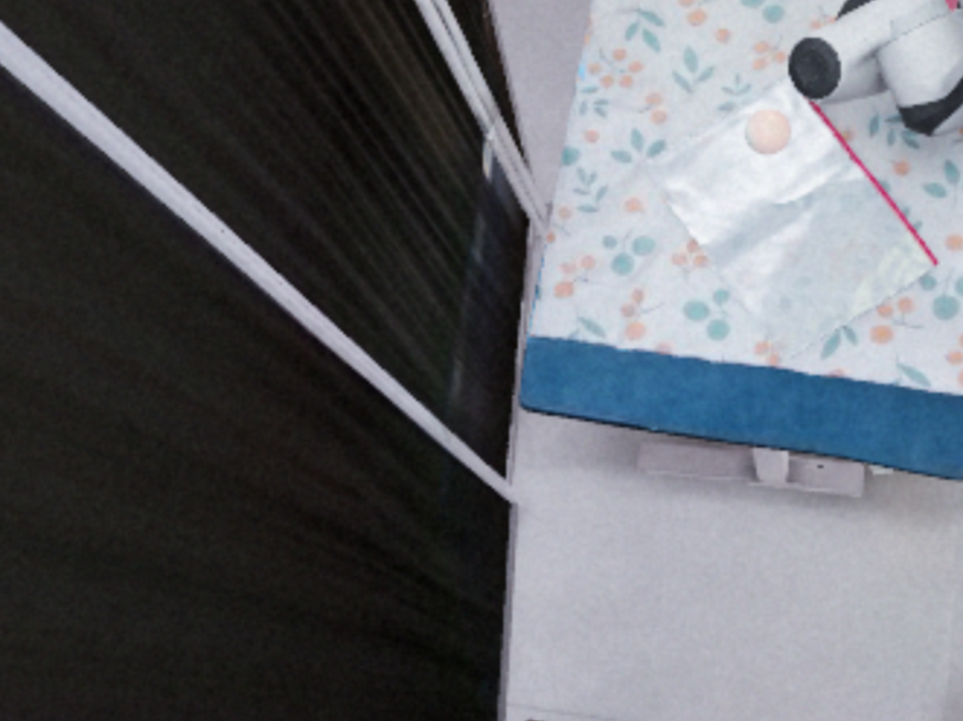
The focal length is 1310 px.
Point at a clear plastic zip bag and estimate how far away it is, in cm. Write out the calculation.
Pixel: (807, 277)
Edges: (721, 116), (861, 313)
Size in pixels = √((861 - 721)² + (313 - 116)²) = 242 px
Actual size ≈ 33.8 cm
Distance = focal length × actual size / size in pixels = 1310 × 33.8 / 242 = 183.0 cm
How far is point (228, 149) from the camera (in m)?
1.25
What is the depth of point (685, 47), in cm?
184.2
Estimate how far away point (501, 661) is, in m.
2.24
